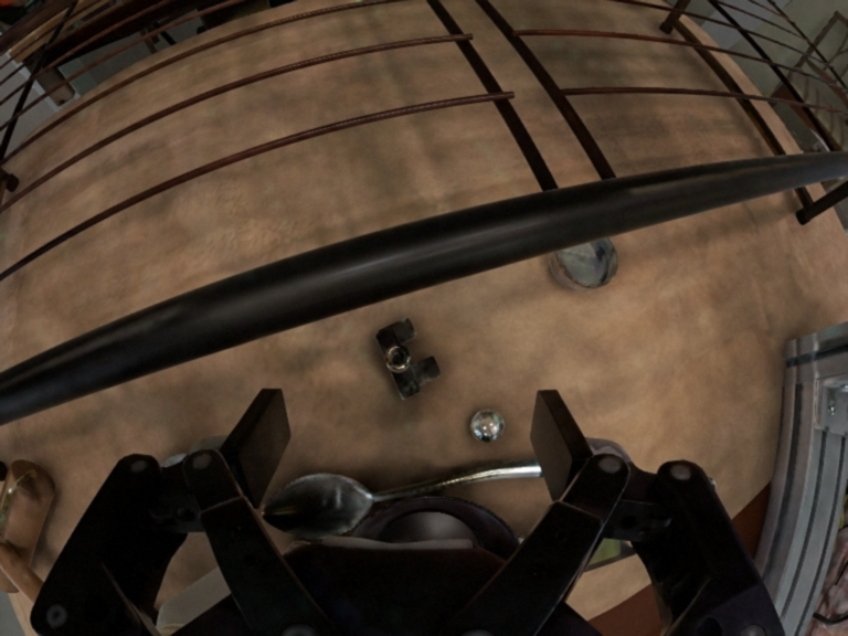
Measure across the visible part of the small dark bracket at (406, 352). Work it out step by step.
Physical span ≈ 3.6 cm
Endpoints: (394, 323), (421, 385)
Apparent span = sqrt((421 - 394)^2 + (385 - 323)^2) = 68 px
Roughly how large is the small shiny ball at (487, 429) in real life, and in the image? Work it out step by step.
Physical span ≈ 1.8 cm
Endpoints: (487, 409), (487, 442)
Apparent span = 442 - 409 = 33 px
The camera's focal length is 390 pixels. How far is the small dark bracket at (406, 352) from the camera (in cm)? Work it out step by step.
Depth = focal length * physical span / apparent span = 390 * 3.6 / 68 = 20.6 cm
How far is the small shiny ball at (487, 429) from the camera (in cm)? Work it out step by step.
Depth = focal length * physical span / apparent span = 390 * 1.8 / 33 = 21.3 cm
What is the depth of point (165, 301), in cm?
6.9
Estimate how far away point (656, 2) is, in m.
0.365
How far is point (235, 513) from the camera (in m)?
0.065
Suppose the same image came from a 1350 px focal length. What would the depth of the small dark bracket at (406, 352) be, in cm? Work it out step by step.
Depth = focal length * physical span / apparent span = 1350 * 3.6 / 68 = 71.5 cm
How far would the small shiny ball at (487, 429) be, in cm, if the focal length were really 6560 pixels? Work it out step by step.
Depth = focal length * physical span / apparent span = 6560 * 1.8 / 33 = 357.8 cm
